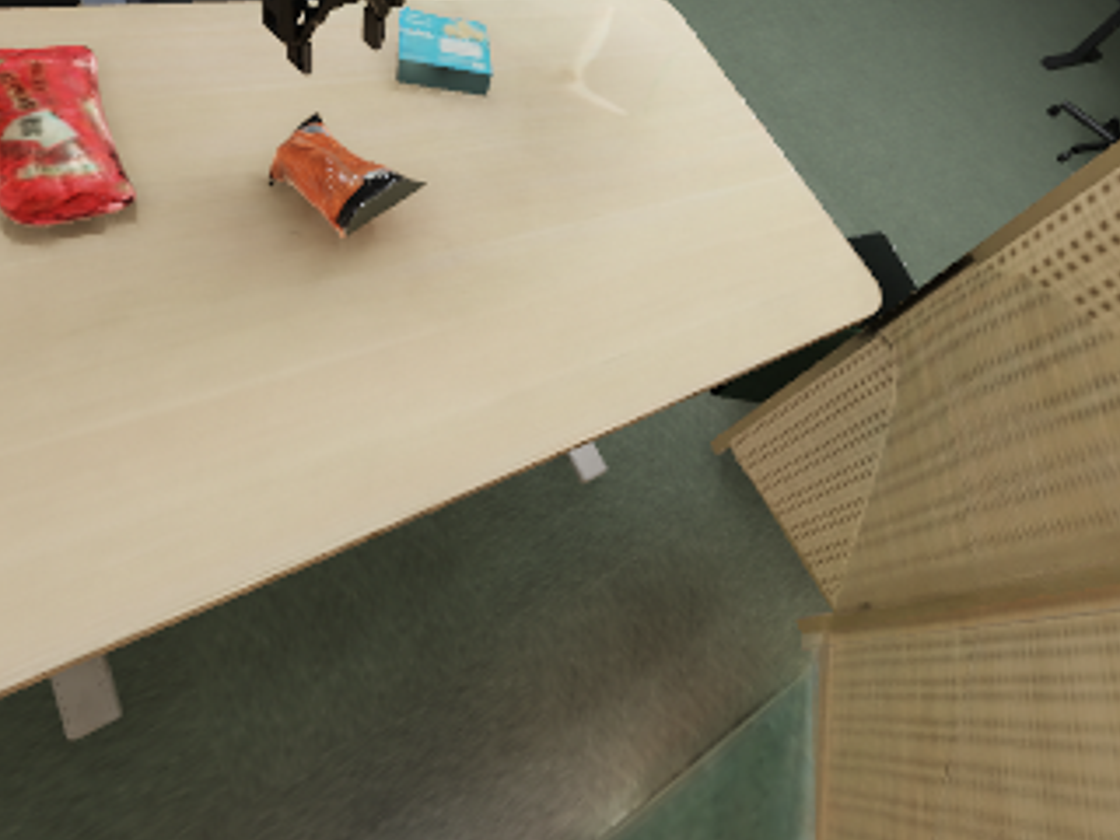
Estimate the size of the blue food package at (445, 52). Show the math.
Real size ~ 11.6 cm
Endpoints: (399, 45), (489, 59)
Size in the image = sqrt((489 - 399)**2 + (59 - 45)**2) = 91 px
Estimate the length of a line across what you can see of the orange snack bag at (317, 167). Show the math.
Real size ~ 13.2 cm
Endpoints: (280, 143), (384, 211)
Size in the image = sqrt((384 - 280)**2 + (211 - 143)**2) = 124 px
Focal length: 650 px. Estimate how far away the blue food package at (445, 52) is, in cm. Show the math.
Depth = focal length * real size / size in the image = 650 * 11.6 / 91 = 82.9 cm
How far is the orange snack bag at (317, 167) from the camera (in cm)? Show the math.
Depth = focal length * real size / size in the image = 650 * 13.2 / 124 = 69.2 cm
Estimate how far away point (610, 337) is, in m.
0.773
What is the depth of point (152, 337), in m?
0.599
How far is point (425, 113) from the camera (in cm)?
84.0
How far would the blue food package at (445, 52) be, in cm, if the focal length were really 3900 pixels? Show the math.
Depth = focal length * real size / size in the image = 3900 * 11.6 / 91 = 497.1 cm
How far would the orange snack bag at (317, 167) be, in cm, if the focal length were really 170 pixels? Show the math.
Depth = focal length * real size / size in the image = 170 * 13.2 / 124 = 18.1 cm
